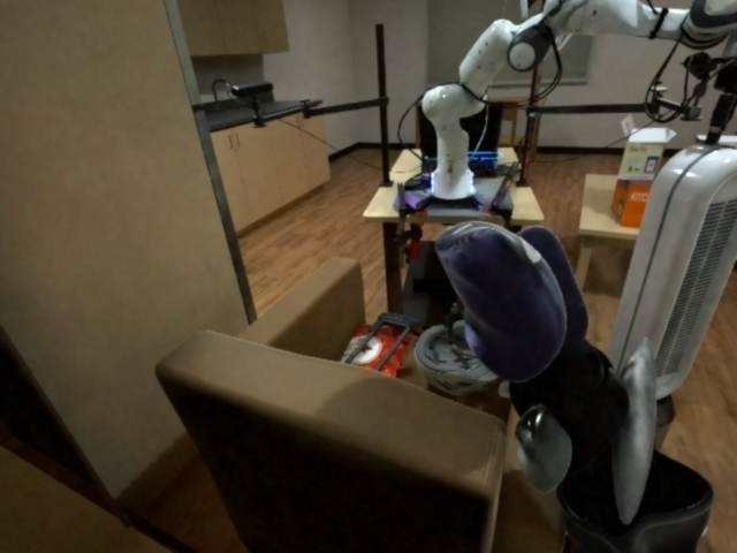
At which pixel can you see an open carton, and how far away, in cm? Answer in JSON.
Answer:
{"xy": [646, 141], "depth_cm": 183.6}

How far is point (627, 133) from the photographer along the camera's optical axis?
1900 mm

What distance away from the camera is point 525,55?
106.0 centimetres

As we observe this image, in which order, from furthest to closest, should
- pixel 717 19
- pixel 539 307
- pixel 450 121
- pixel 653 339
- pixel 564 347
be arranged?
pixel 450 121, pixel 653 339, pixel 717 19, pixel 564 347, pixel 539 307

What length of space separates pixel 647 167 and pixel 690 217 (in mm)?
1247

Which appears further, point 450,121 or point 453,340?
point 450,121

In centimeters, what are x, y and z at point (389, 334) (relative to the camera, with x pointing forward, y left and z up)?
(128.1, -6.9, -18.9)

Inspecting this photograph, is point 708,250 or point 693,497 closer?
point 693,497

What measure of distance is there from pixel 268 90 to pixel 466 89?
2.254 ft

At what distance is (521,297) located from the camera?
0.412 meters

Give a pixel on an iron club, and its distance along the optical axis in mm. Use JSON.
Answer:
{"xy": [638, 387], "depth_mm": 518}

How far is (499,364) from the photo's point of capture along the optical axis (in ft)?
1.557

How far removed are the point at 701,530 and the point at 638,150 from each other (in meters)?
1.842

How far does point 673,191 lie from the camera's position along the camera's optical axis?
0.905 metres

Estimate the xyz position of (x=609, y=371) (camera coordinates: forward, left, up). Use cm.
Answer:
(50.7, -31.0, -12.2)

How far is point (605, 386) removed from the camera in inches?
19.48

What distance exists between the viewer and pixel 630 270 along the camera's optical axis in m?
1.055

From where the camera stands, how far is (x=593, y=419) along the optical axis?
47.5 centimetres

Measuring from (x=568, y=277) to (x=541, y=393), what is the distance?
0.157 metres
